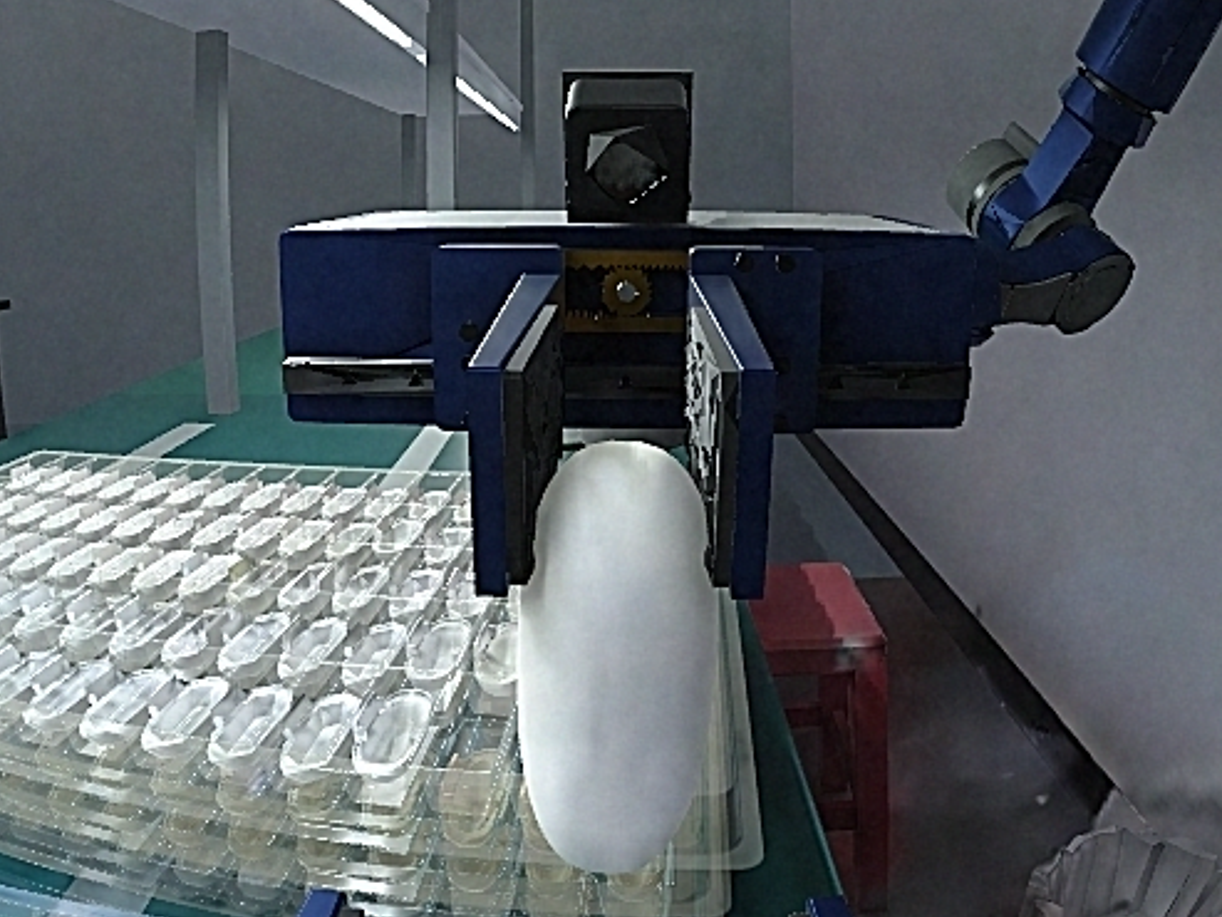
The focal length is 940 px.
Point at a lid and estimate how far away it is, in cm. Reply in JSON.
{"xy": [598, 786], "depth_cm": 10.1}
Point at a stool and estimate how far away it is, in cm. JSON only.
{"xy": [843, 650], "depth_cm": 117.4}
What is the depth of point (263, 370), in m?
1.631
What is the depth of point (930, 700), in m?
1.822
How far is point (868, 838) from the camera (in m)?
1.190
